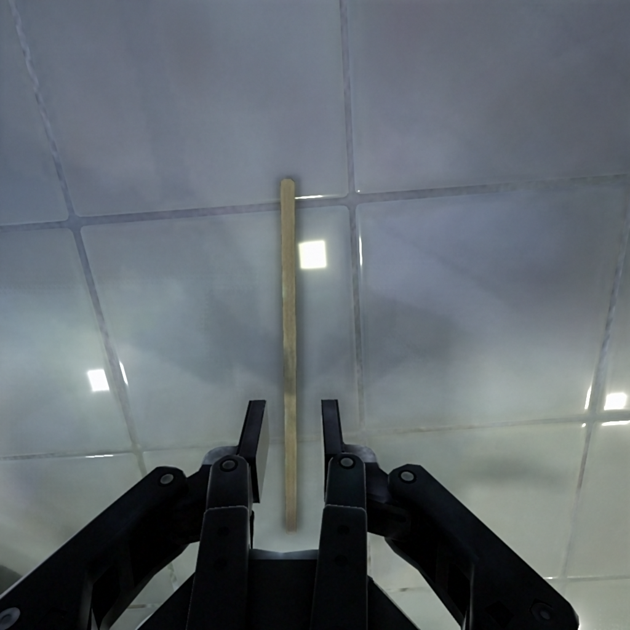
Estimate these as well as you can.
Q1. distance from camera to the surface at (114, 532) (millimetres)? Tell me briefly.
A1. Maybe 116 mm.

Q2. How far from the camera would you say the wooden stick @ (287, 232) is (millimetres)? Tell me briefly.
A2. Roughly 174 mm.

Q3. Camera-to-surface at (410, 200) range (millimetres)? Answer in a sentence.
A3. The surface at (410, 200) sits about 173 mm away.

